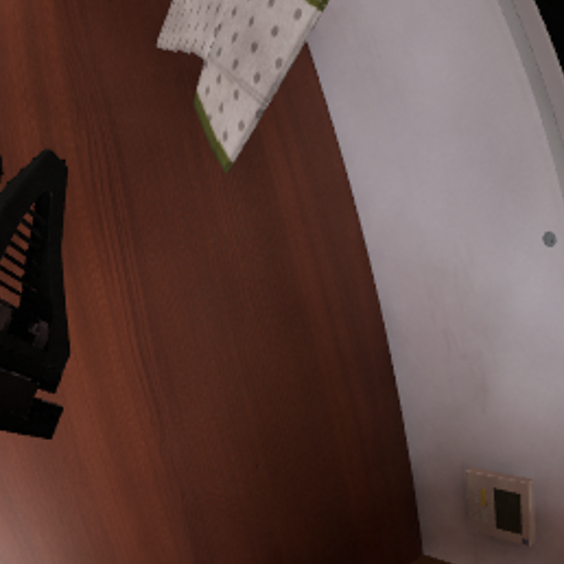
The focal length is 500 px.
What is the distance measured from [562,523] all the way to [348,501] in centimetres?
34.4

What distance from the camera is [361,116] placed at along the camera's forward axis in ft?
2.459

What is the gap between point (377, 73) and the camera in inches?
27.42

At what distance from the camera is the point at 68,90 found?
22.56 inches

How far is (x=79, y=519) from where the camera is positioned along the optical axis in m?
0.548

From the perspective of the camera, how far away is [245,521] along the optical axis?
0.671 m

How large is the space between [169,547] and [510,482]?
48.8cm

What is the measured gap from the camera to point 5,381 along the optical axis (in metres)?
0.139

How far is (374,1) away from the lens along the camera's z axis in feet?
2.137

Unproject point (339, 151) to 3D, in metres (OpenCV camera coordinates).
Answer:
(0.098, -0.213, 0.809)

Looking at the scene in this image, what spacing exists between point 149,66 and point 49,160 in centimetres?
54.3

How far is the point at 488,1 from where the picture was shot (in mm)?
512

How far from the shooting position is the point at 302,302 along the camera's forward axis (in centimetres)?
74.5

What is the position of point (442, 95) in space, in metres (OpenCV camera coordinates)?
(0.221, -0.243, 0.617)

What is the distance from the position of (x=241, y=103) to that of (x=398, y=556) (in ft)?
2.764

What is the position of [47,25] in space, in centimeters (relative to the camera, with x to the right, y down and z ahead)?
(-31.0, -34.3, 55.7)

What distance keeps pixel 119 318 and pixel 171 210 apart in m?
0.157
